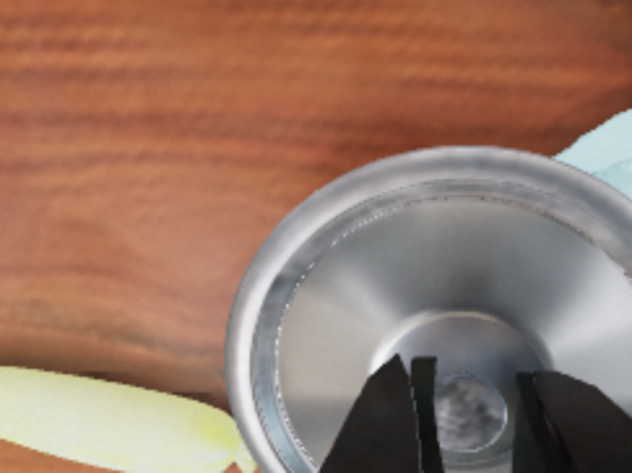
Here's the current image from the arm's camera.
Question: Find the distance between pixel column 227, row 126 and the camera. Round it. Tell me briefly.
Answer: The depth is 5in.

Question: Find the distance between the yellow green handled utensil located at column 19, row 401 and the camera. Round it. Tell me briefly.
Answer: The depth is 6in.

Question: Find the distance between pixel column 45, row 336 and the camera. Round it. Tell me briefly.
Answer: The depth is 7in.

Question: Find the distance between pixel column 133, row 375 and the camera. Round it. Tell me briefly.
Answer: The depth is 7in.

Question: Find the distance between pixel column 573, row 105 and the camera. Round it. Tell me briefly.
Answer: The depth is 5in.

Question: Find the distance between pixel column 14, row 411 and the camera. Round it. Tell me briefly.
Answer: The depth is 6in.

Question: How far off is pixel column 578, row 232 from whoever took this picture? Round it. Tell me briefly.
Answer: Maybe 4in.

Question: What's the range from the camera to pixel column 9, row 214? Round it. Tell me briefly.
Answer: 6in.

